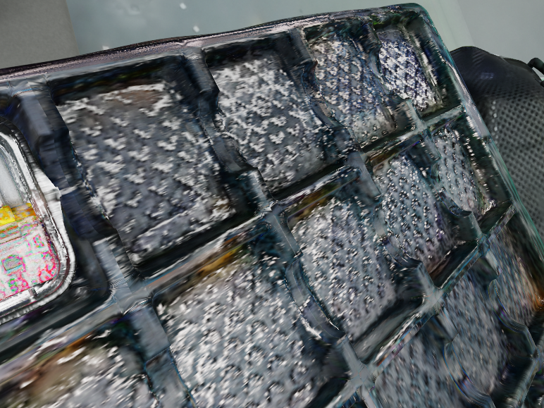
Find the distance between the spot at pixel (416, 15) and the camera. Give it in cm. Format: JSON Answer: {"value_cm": 22.8}
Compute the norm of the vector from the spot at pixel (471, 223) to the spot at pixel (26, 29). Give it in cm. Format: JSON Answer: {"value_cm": 79.5}
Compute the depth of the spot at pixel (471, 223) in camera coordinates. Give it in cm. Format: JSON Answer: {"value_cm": 19.7}
